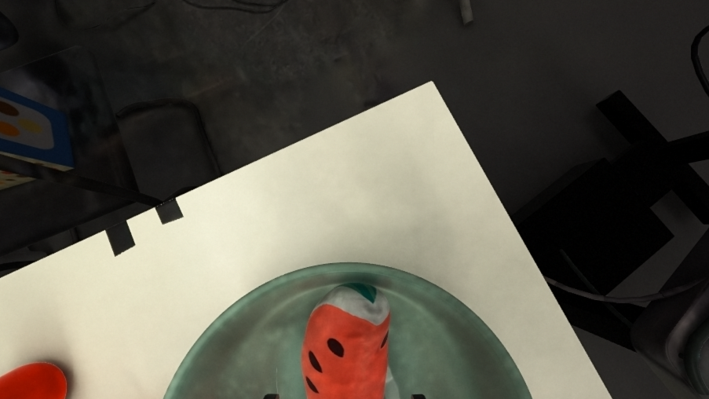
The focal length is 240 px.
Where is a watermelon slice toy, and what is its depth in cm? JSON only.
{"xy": [338, 391], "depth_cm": 12.7}
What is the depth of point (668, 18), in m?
1.100
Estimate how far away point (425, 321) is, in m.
0.151
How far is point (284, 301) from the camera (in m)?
0.134
